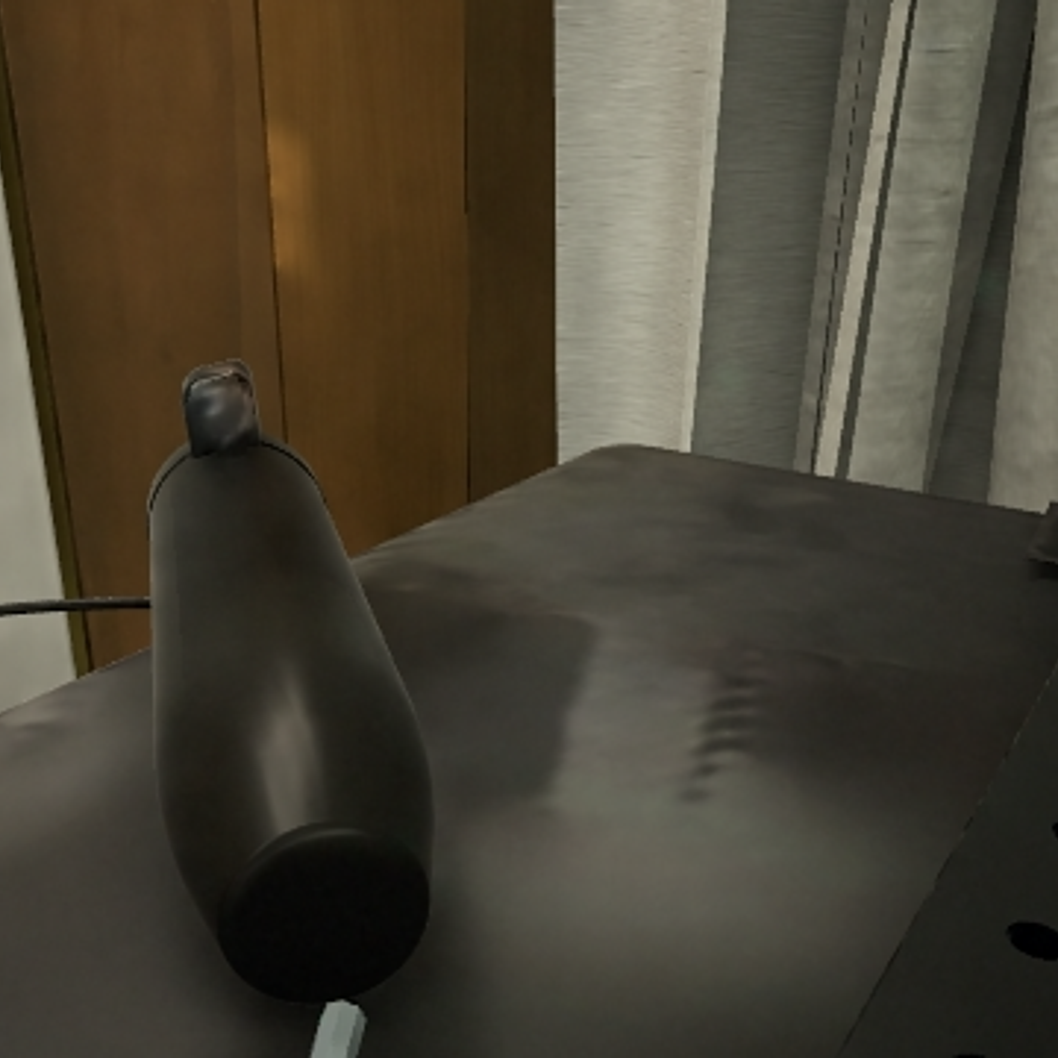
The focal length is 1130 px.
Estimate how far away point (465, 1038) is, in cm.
14.0
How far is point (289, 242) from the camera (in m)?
1.537
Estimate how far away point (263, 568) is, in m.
0.181
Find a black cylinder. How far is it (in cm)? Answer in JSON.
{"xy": [330, 709], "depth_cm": 14.4}
